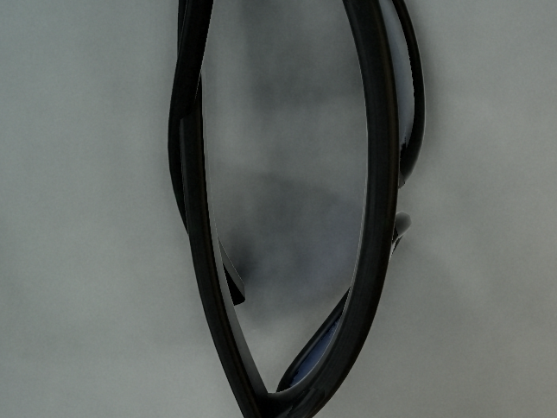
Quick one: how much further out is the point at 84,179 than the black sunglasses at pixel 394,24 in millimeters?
36 mm.

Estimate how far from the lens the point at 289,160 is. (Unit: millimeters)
199 mm.

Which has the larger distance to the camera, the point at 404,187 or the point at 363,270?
The point at 404,187.

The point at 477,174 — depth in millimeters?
201 mm.

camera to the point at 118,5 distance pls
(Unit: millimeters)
181 mm.

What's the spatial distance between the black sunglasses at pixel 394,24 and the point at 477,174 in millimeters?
53 mm.

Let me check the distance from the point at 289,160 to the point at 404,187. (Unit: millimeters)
30 mm.

